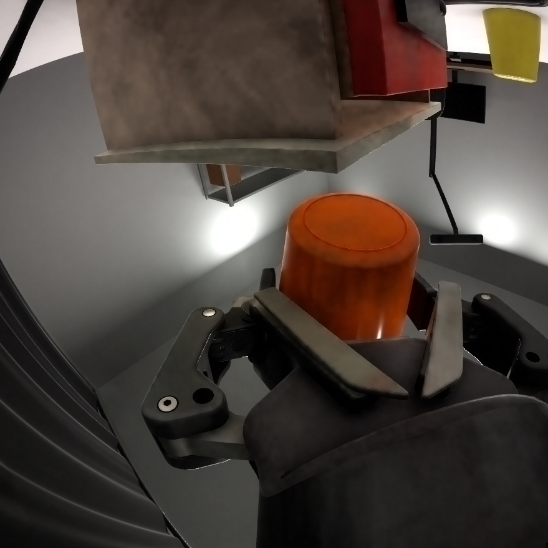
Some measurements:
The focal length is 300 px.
(1) Tell me how far into the scene the yellow cup seen at x=508, y=42 sits, measured from the camera.
[A] 20 centimetres [B] 34 centimetres [C] 58 centimetres [D] 11 centimetres
Solution: A
(2) What's the horizontal offset of the yellow cup seen at x=508, y=42 from the tool tip in this view?
[A] 22 centimetres to the left [B] 22 centimetres to the right
Solution: B
